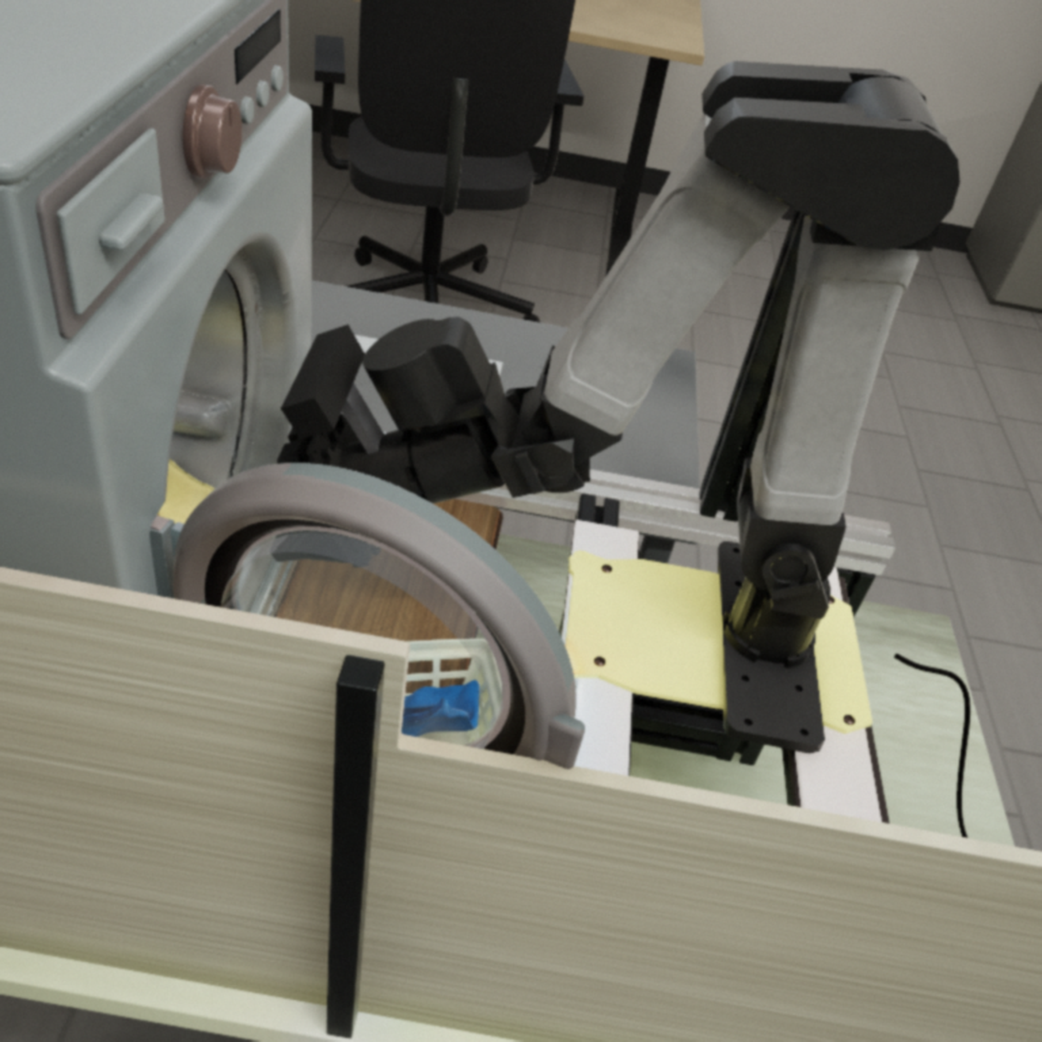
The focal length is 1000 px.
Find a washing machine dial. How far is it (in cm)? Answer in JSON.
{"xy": [216, 117], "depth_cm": 54.0}
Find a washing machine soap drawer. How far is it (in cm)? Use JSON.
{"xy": [90, 227], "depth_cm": 44.3}
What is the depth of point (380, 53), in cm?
221.1
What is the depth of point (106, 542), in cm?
51.1
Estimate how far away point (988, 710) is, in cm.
208.1
